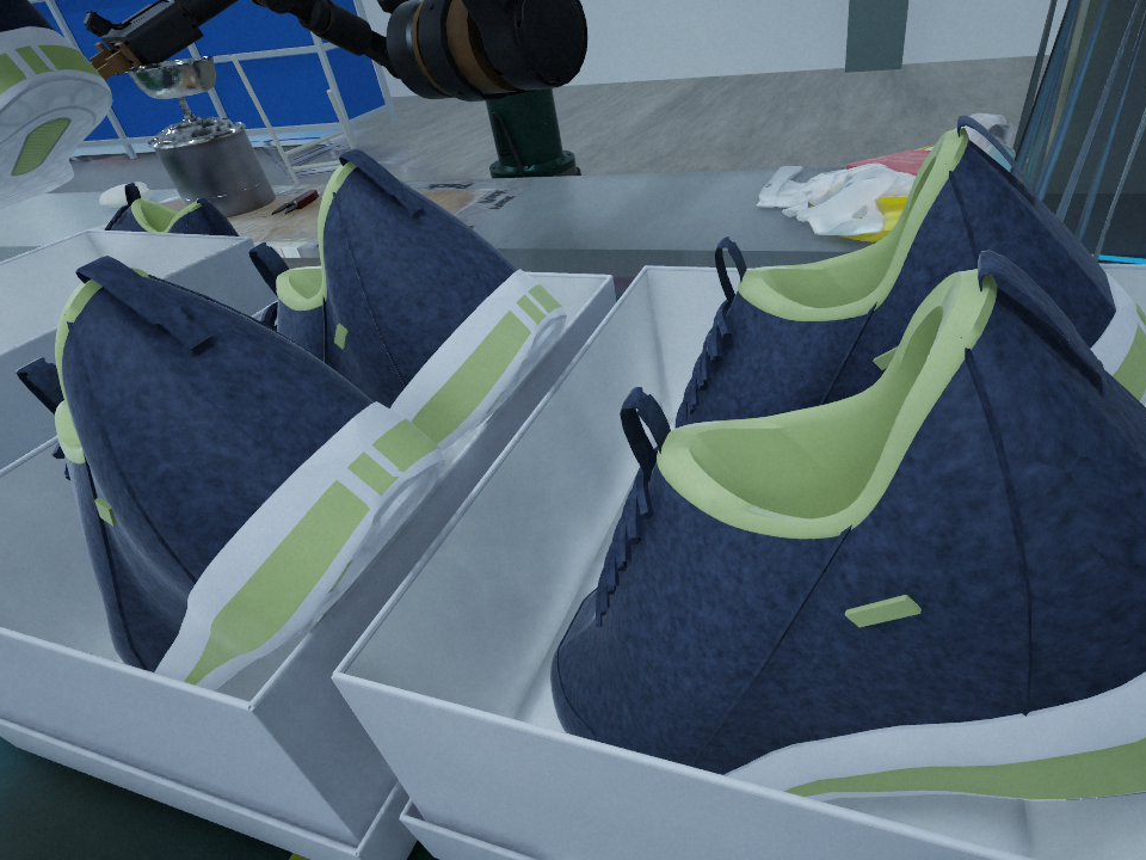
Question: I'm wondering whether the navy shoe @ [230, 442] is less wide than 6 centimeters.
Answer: no

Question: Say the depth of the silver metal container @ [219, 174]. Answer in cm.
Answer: 94.3 centimeters

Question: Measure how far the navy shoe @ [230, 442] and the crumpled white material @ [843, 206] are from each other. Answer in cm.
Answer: 62.6 centimeters

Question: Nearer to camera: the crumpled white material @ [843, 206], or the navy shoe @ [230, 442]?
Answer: the navy shoe

